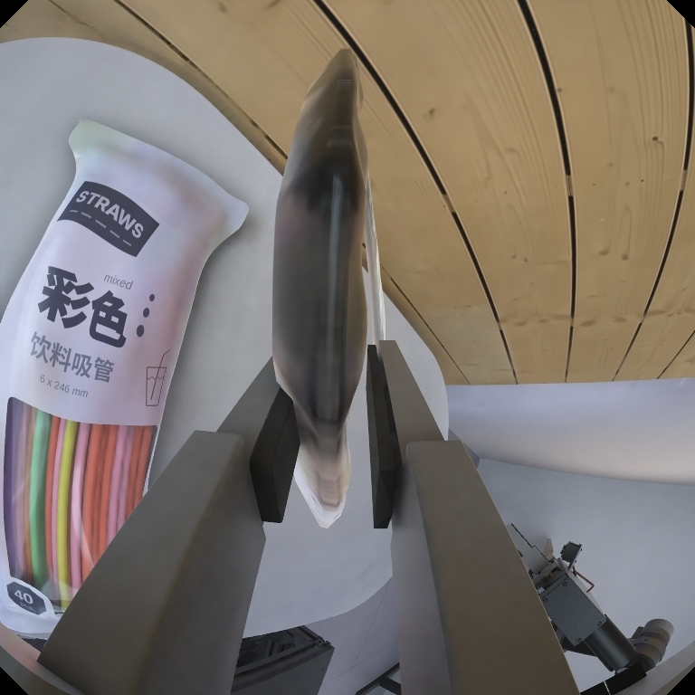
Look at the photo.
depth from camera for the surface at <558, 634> 27.8 cm
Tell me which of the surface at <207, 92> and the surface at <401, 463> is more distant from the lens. The surface at <207, 92>
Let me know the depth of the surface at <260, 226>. 22.3 cm
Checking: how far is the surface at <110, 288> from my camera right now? 11.7 cm
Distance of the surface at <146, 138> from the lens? 14.5 cm
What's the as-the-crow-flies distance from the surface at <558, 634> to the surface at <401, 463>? 57.8 cm
